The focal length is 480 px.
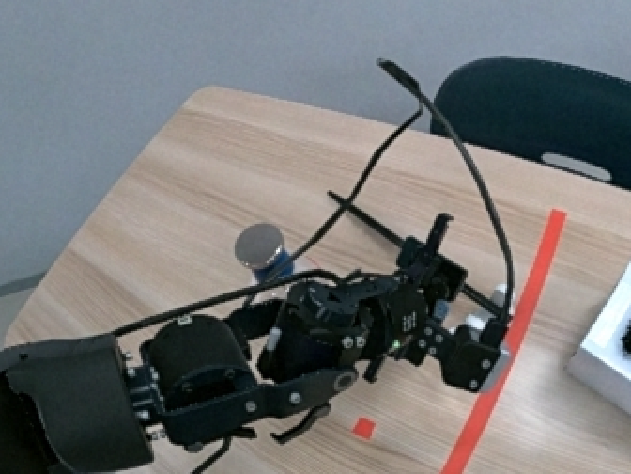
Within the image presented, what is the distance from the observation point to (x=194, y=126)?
79.8 cm

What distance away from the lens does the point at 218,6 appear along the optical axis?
0.952 metres

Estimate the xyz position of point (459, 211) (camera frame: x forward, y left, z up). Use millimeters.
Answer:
(575, -178, 30)

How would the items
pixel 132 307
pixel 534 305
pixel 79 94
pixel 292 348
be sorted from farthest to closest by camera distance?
1. pixel 79 94
2. pixel 132 307
3. pixel 534 305
4. pixel 292 348

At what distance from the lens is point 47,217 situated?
140.6cm

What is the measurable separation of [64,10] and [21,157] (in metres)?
0.504

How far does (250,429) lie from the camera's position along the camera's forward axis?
280 mm

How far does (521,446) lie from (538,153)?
1.403ft

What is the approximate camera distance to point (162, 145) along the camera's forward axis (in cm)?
79.4

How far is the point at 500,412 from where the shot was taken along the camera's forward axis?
1.437 feet

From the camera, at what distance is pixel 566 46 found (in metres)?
1.165

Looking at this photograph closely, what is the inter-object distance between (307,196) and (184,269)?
7.68 inches

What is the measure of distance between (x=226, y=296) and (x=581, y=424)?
371 millimetres

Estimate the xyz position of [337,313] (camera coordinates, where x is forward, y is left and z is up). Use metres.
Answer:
(0.277, -0.012, -0.044)

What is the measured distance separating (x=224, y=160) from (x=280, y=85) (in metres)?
0.507

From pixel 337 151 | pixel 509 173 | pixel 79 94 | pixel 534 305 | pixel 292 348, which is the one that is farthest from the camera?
pixel 79 94

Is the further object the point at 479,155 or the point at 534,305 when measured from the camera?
the point at 479,155

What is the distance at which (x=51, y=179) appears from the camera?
127.7 cm

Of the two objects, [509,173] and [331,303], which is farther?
[509,173]

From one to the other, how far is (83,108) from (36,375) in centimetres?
106.4

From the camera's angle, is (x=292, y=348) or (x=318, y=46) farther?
(x=318, y=46)

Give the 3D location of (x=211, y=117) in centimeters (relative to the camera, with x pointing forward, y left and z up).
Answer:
(80.0, 18.2, 20.5)

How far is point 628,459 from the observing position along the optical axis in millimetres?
370
